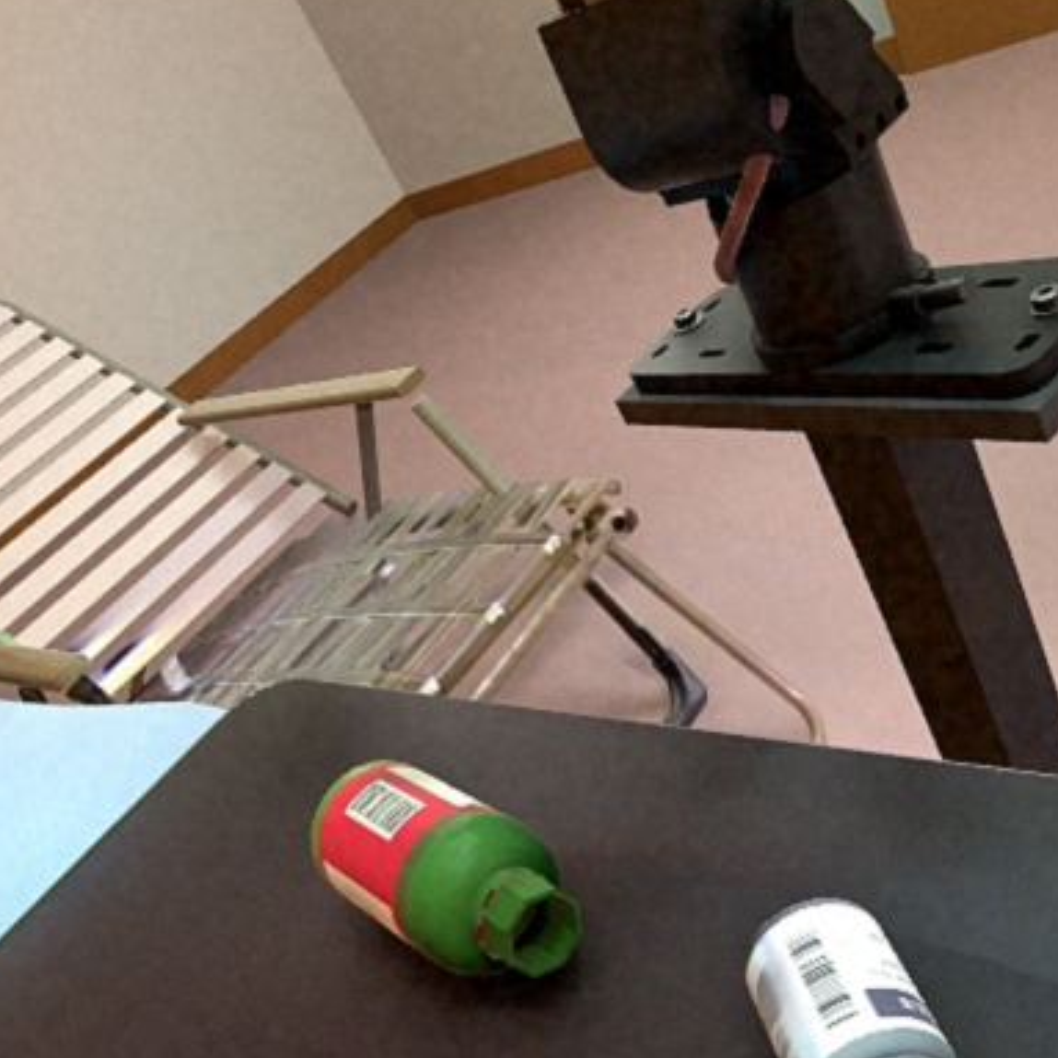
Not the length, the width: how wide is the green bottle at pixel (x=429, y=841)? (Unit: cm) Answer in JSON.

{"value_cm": 3.9}

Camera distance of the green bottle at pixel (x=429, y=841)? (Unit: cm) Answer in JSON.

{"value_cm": 31.1}

